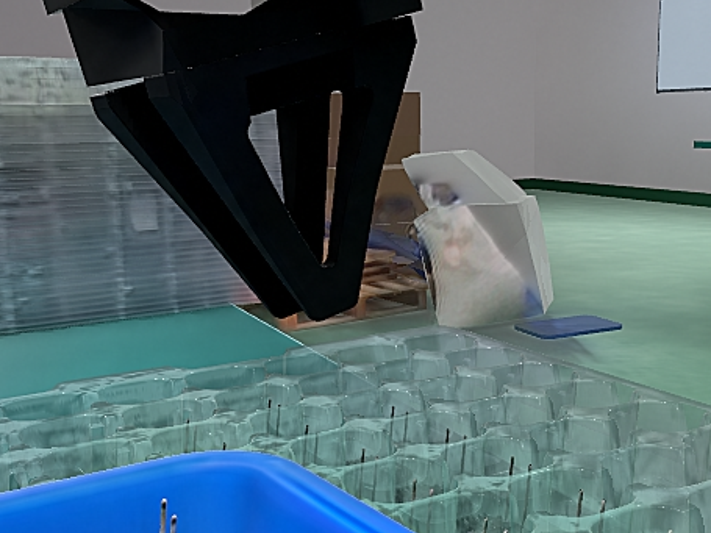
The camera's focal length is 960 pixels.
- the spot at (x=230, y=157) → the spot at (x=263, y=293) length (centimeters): 5
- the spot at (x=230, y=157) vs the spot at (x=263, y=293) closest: spot at (x=230, y=157)
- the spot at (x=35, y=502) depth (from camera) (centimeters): 18
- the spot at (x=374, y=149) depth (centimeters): 25
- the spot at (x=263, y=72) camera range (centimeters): 23
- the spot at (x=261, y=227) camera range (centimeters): 24
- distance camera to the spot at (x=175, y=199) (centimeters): 27
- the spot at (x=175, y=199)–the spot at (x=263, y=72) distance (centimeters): 5
